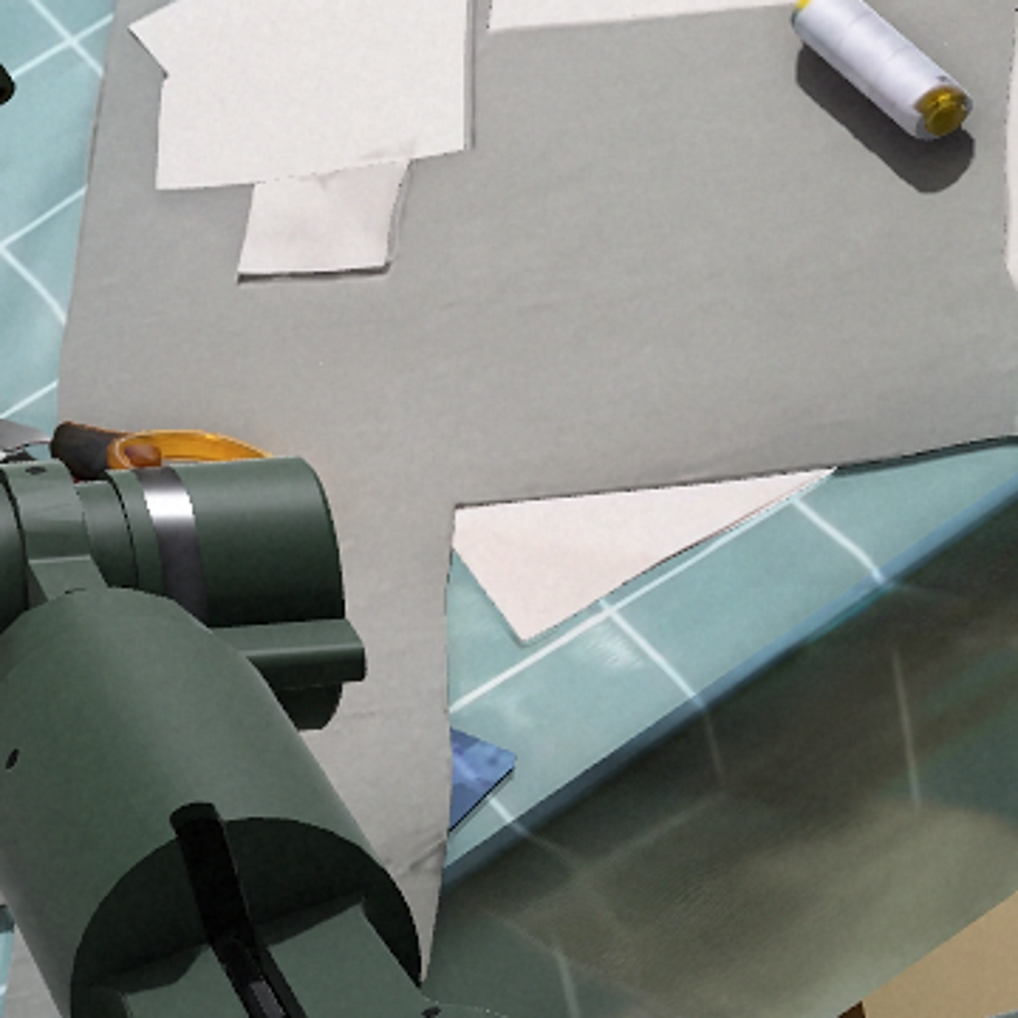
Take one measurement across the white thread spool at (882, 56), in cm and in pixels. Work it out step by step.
Real size ≈ 2.1 cm
Edge pixels: (856, 87), (901, 35)
Size in pixels = √((901 − 856)² + (87 − 35)²) = 69 px
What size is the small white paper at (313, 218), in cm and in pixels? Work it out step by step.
Real size ≈ 4.3 cm
Edge pixels: (249, 222), (390, 215)
Size in pixels = √((390 − 249)² + (222 − 215)²) = 141 px
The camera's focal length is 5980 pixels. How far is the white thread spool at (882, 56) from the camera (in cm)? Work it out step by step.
Distance = focal length × real size / size in pixels = 5980 × 2.1 / 69 = 182.0 cm
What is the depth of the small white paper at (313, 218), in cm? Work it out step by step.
Distance = focal length × real size / size in pixels = 5980 × 4.3 / 141 = 182.4 cm
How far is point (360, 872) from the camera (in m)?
1.264
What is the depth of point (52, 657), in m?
1.357
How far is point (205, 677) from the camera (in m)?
1.335
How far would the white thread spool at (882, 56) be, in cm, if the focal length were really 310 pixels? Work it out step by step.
Distance = focal length × real size / size in pixels = 310 × 2.1 / 69 = 9.4 cm
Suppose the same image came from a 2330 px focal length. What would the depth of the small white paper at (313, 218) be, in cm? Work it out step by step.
Distance = focal length × real size / size in pixels = 2330 × 4.3 / 141 = 71.1 cm
